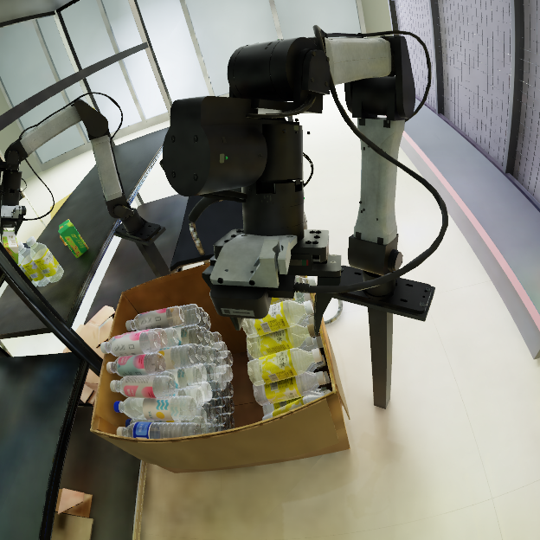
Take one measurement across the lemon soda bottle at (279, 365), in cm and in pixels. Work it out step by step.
True size ≈ 15.1 cm
Opposite edges: (248, 375), (313, 356)
Size in the image = √((313 - 248)² + (375 - 356)²) = 68 px
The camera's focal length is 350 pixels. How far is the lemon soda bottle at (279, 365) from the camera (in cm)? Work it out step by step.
Distance = focal length · true size / size in the image = 350 · 15.1 / 68 = 77.7 cm
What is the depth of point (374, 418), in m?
1.010
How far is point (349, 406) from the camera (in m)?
1.060
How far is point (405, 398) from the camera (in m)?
1.034
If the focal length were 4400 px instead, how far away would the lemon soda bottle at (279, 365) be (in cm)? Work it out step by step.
Distance = focal length · true size / size in the image = 4400 · 15.1 / 68 = 977.1 cm
